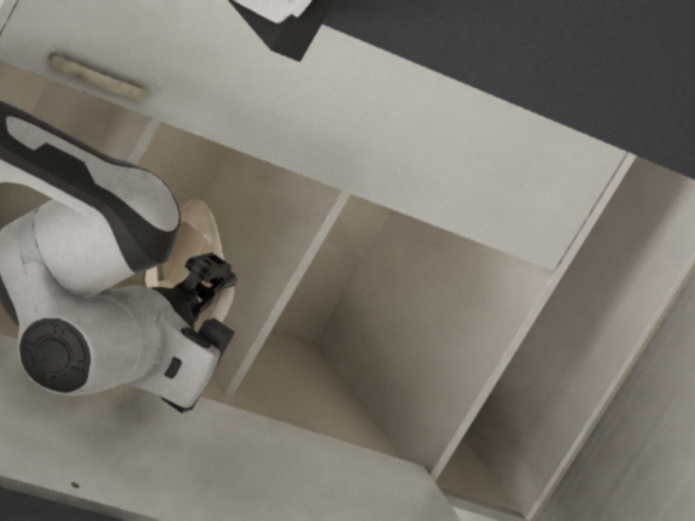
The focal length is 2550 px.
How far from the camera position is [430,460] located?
280.5 centimetres

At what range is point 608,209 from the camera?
2927mm

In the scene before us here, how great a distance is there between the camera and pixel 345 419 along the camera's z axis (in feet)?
9.40

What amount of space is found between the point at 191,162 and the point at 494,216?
0.39 meters

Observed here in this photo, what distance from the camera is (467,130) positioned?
2587 millimetres

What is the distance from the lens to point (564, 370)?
9.541 ft

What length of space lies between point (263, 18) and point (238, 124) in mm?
610

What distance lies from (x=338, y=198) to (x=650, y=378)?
1.373 ft

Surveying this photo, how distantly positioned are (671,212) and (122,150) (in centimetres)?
65.1

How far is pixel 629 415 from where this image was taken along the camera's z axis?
2819mm

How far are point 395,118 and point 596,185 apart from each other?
0.27 m

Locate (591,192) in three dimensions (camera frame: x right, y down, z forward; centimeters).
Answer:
(25.7, -7.2, 269.0)

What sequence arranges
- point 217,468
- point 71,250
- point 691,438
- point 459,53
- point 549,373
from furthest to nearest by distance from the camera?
1. point 549,373
2. point 691,438
3. point 217,468
4. point 71,250
5. point 459,53

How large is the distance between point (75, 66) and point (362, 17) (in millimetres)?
482

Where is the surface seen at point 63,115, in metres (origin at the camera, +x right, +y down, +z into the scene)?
(-0.299, -0.153, 2.683)

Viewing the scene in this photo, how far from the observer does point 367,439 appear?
2.85 metres

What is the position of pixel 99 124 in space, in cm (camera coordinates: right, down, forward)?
(-25.4, -13.9, 261.2)

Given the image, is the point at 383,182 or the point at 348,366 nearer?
the point at 383,182

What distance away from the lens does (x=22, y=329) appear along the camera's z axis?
2.30 meters

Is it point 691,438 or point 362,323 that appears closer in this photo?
point 691,438

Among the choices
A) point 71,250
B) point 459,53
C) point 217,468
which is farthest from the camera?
point 217,468

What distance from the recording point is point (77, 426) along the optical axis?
2.41 metres
